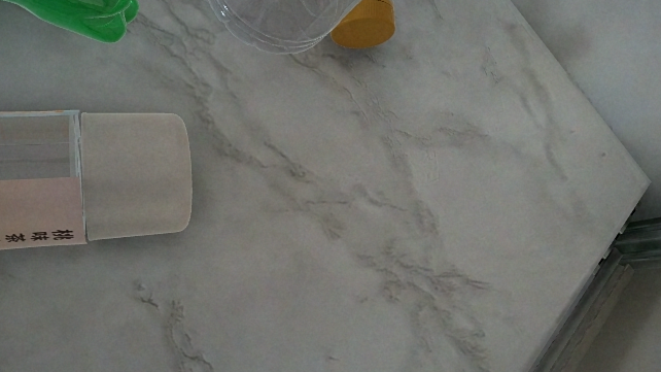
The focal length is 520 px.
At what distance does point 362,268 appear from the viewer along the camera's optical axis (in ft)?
1.00

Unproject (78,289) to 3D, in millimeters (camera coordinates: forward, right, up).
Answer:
(248, -120, -49)

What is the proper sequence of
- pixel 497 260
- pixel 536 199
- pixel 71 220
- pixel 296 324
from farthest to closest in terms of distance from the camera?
pixel 536 199, pixel 497 260, pixel 296 324, pixel 71 220

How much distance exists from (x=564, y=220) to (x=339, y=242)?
0.18 meters

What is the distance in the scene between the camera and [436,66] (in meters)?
0.36

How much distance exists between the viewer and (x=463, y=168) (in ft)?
1.15

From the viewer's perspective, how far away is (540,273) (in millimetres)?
356

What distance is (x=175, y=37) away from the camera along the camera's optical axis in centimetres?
29.3

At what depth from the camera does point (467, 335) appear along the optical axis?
0.32m

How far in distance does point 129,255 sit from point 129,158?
68 mm

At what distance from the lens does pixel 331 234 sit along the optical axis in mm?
303

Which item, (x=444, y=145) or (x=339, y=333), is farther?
(x=444, y=145)

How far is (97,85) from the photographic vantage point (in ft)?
0.89

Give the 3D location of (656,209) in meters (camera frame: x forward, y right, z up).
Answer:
(0.436, 0.274, -0.020)

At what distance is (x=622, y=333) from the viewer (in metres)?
0.41

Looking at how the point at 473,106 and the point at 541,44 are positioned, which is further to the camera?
the point at 541,44

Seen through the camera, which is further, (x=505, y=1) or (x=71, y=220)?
(x=505, y=1)

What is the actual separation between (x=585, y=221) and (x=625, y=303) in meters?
0.10

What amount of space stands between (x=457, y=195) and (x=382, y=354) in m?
0.12

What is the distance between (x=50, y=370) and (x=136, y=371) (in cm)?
3.7

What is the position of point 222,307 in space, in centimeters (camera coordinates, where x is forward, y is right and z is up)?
(27.1, -5.6, -6.3)

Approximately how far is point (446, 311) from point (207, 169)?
0.550 ft

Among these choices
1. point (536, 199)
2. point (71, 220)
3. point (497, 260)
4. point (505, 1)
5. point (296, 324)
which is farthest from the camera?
point (505, 1)
